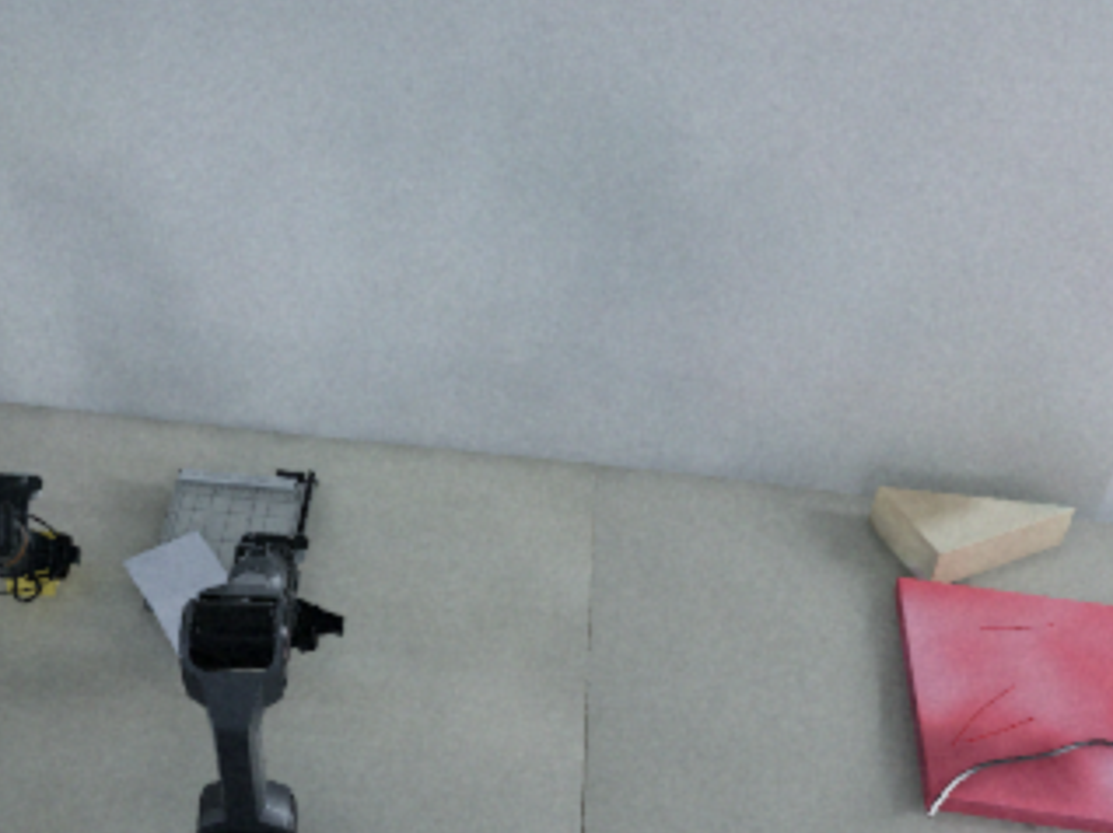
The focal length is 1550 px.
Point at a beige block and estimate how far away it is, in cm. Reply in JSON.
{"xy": [1009, 533], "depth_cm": 206.3}
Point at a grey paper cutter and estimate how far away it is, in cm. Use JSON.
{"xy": [215, 516], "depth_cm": 207.4}
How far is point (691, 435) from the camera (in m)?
2.19
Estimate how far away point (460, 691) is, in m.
1.90
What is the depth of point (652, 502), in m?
2.18
